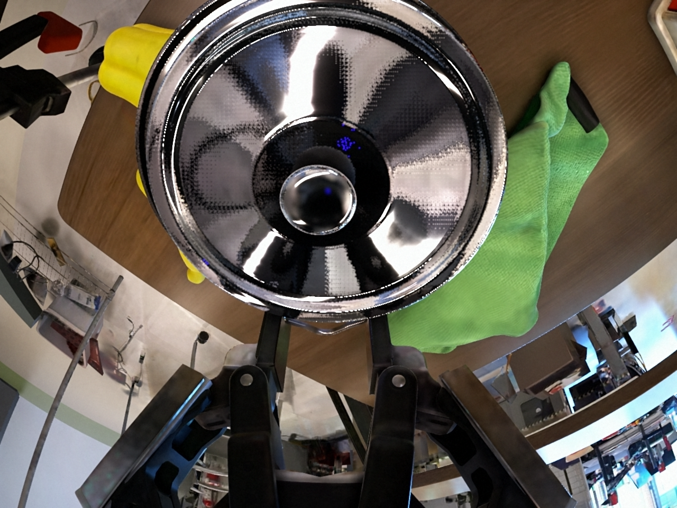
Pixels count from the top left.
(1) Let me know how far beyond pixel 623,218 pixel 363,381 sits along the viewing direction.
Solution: 147 mm
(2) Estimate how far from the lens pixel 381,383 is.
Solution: 93 mm
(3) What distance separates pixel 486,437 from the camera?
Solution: 73 mm
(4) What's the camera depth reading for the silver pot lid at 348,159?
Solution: 75 mm
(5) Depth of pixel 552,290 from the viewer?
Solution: 263 mm
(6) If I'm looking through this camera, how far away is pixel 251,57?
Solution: 64 mm
